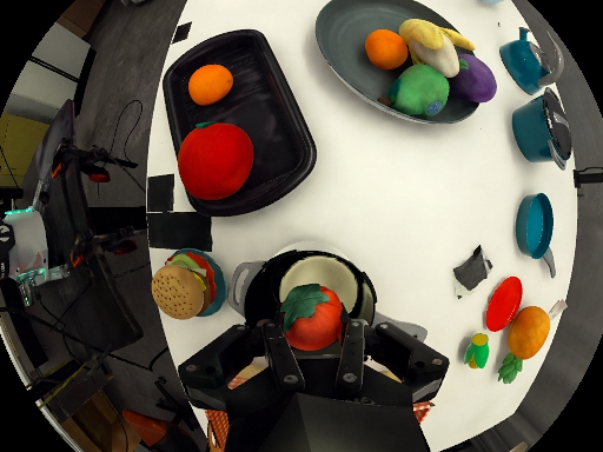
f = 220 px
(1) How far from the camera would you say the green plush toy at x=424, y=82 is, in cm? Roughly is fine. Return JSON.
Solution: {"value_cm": 18}
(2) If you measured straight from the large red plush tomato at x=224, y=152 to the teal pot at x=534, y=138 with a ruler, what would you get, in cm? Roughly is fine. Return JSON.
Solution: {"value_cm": 43}
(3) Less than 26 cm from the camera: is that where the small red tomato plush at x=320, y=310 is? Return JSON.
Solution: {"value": true}
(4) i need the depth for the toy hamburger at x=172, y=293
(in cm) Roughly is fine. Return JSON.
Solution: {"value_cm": 19}
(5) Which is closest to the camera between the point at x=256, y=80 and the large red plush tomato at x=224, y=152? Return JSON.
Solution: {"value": "large red plush tomato at x=224, y=152"}
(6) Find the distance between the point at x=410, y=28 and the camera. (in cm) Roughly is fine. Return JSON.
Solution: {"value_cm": 17}
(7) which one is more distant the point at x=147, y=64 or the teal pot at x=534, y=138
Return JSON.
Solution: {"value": "point at x=147, y=64"}
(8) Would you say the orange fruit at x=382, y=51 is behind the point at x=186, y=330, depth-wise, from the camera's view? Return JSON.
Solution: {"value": false}
